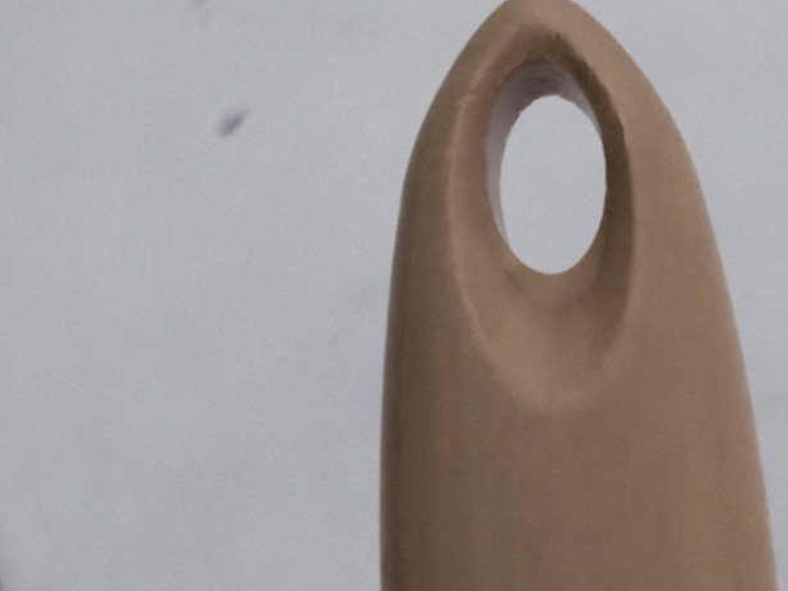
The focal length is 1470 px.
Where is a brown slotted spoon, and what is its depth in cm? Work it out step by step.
Pixel: (571, 389)
Edge pixels: (387, 310), (734, 310)
Span in the image = 734 - 387 = 347 px
Physical span ≈ 2.1 cm
Distance = focal length × physical span / span in the image = 1470 × 2.1 / 347 = 8.9 cm
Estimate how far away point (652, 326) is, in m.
0.09
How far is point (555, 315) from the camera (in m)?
0.09
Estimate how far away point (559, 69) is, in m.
0.10
